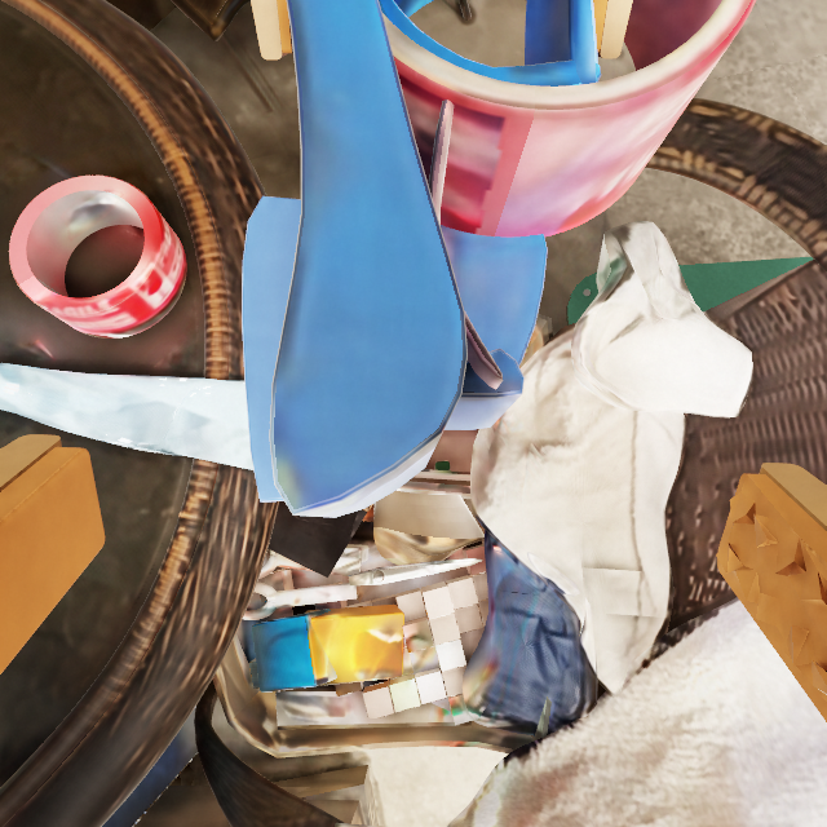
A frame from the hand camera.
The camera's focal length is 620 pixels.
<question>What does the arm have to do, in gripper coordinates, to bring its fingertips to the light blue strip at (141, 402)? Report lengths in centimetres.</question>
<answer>18.6 cm to the left, 12.1 cm down, 32.6 cm forward</answer>
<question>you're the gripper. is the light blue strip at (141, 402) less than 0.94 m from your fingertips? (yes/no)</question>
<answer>Yes</answer>
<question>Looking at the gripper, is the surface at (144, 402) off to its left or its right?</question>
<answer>Left</answer>
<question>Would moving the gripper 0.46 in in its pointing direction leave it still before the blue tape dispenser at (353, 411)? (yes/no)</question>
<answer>Yes</answer>
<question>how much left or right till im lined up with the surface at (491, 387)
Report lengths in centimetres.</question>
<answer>1.4 cm to the right</answer>
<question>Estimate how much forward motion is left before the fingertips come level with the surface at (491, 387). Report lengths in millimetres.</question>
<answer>46 mm</answer>
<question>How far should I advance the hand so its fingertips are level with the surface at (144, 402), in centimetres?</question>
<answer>32.6 cm</answer>
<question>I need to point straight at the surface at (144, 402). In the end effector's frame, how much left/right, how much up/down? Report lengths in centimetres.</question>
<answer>18.5 cm to the left, 12.1 cm down</answer>
